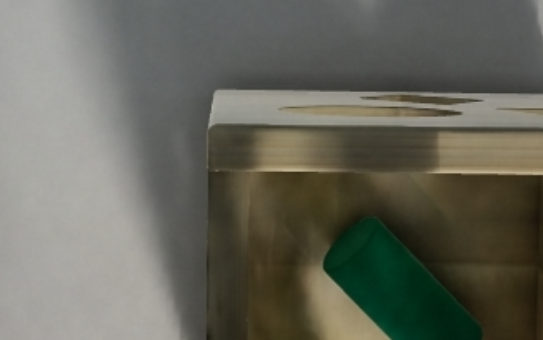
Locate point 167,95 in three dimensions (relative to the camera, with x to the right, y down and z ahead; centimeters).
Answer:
(-4.2, -3.0, 27.7)

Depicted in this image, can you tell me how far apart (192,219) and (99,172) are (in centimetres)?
4.2

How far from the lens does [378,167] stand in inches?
5.63

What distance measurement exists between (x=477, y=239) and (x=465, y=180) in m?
0.024

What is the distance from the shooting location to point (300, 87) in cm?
28.1

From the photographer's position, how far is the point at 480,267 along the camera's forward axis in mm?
292

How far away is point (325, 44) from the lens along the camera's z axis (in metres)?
0.279

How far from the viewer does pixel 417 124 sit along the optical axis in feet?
0.485

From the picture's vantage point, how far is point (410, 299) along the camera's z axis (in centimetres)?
26.2

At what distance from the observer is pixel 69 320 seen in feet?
0.944

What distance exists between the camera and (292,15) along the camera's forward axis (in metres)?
0.276

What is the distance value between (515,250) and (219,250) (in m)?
0.171

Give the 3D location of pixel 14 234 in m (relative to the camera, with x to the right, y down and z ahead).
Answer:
(-0.104, 0.025, 0.280)

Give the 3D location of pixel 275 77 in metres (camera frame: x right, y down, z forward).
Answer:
(0.002, -0.038, 0.280)

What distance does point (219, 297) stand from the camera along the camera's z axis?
0.531 ft
